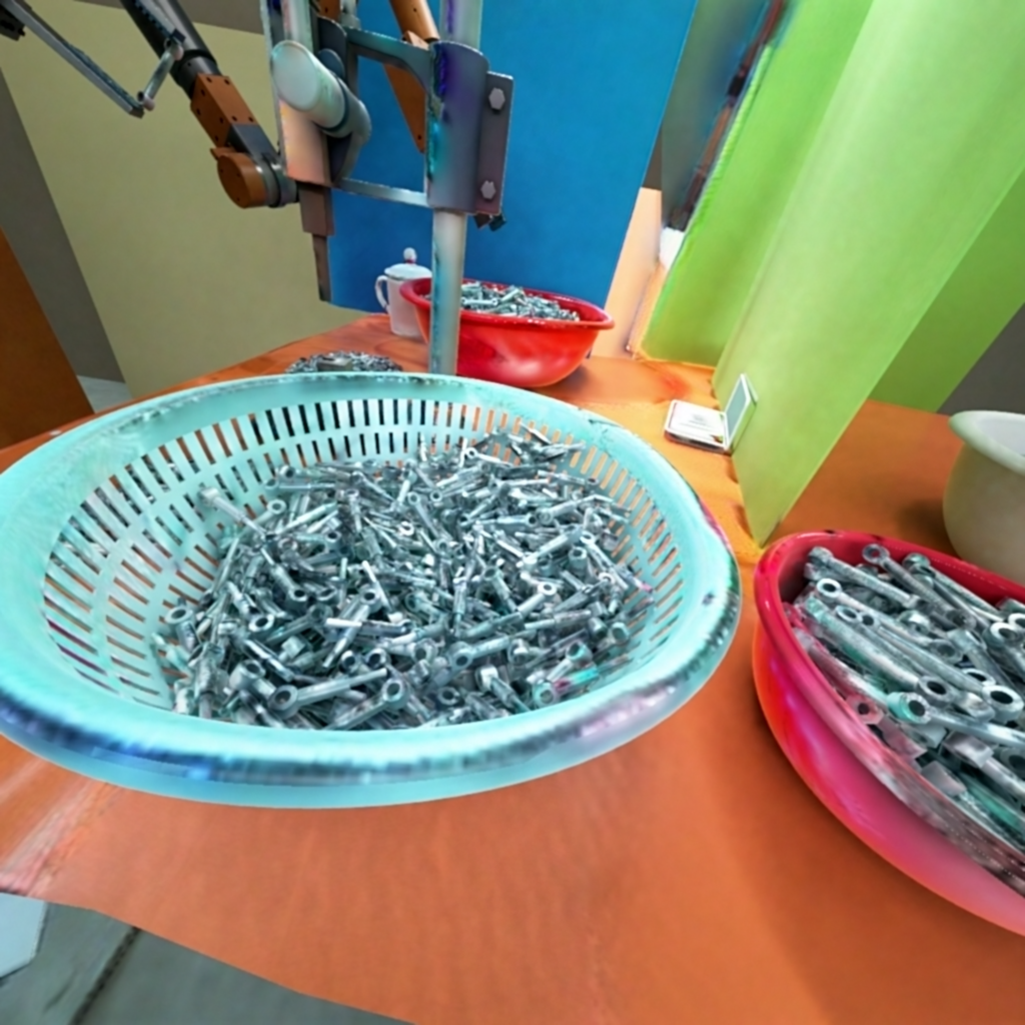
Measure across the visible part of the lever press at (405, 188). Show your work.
Physical size ≈ 15.8 cm
Edges: (298, 188), (502, 188)
Size in pixels = 502 - 298 = 204 px
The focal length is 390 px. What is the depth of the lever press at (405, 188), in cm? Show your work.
Depth = focal length × physical size / size in pixels = 390 × 15.8 / 204 = 30.2 cm
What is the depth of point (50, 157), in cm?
136.4
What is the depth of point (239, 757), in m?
0.078
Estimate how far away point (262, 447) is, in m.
0.263
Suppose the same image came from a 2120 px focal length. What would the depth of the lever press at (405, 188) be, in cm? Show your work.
Depth = focal length × physical size / size in pixels = 2120 × 15.8 / 204 = 164.2 cm
